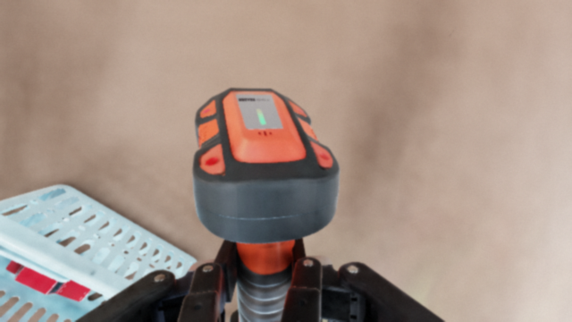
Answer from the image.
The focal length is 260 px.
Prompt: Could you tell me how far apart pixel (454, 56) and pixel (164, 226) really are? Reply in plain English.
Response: Roughly 23.4 inches in a straight line.

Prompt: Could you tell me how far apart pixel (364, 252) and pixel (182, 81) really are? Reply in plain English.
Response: Roughly 17.9 inches in a straight line.

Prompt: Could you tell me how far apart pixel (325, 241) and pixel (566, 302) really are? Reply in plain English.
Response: Roughly 28.8 inches in a straight line.

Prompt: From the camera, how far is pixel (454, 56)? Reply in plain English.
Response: Estimated at 18.7 inches.

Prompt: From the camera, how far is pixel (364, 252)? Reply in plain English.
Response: It's 20.3 inches away.

